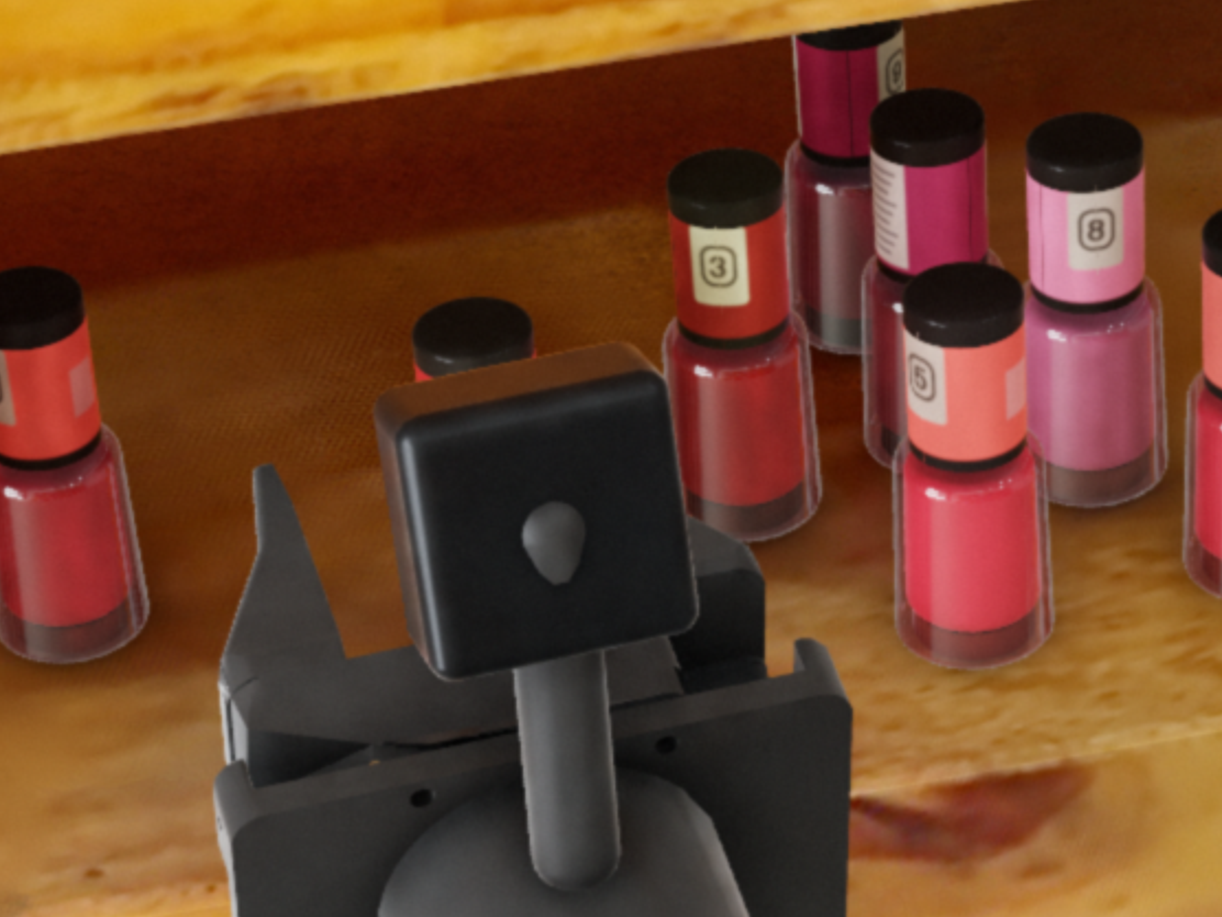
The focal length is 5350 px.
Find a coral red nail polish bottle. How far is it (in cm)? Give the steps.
Pixel: (994, 520)
Endpoints: (894, 555), (1050, 546)
Size in pixels = √((1050 − 894)² + (555 − 546)²) = 156 px
True size ≈ 2.9 cm
Depth = focal length × true size ÷ size in pixels = 5350 × 2.9 ÷ 156 = 99.5 cm
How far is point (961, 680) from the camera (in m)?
0.989
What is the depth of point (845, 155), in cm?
106.1
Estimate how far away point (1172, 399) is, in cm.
106.2
